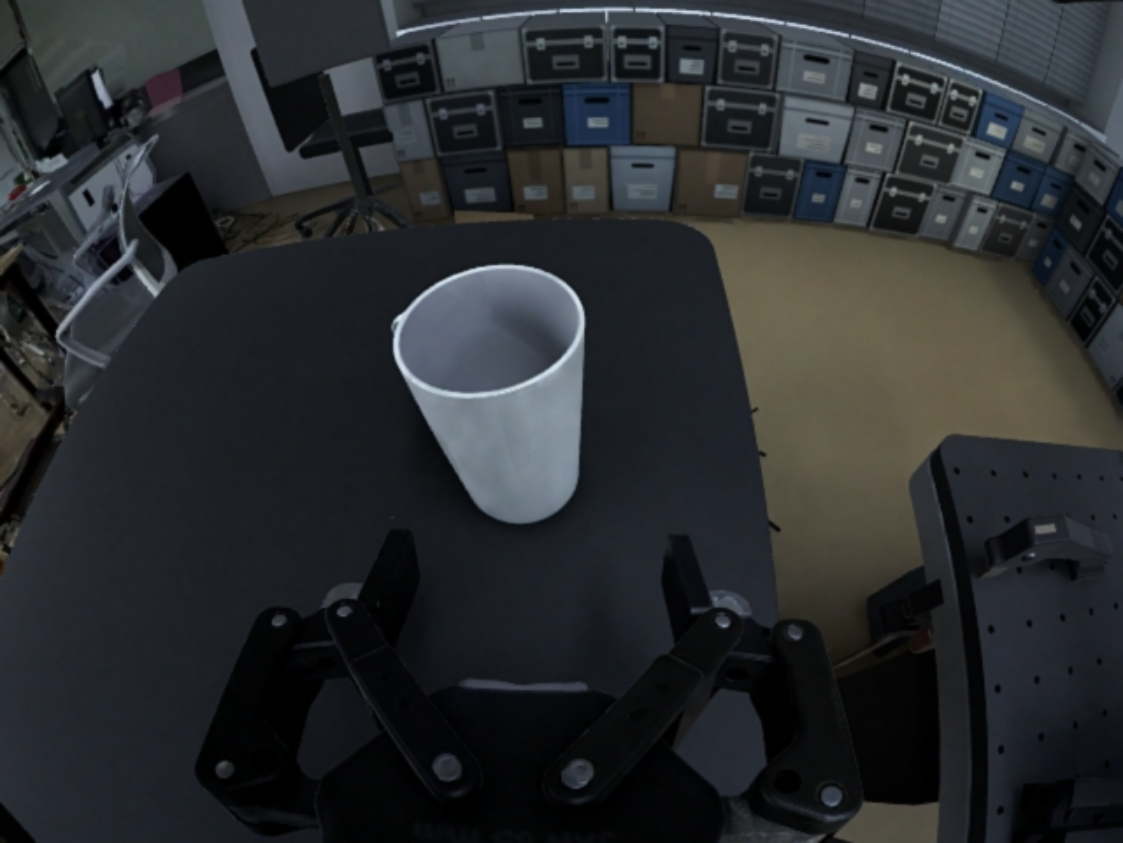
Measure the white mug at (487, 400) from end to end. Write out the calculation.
Physical size ≈ 13.4 cm
Edge pixels: (487, 265), (487, 514)
Apparent size = 514 − 265 = 249 px
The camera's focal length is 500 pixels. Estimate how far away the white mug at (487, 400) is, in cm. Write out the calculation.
Distance from the camera = focal length × physical size / apparent size = 500 × 13.4 / 249 = 26.9 cm
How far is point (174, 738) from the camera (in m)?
0.204
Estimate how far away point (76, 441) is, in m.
0.360
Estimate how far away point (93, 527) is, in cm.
29.7
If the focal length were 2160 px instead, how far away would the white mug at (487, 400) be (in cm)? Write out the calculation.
Distance from the camera = focal length × physical size / apparent size = 2160 × 13.4 / 249 = 116.2 cm
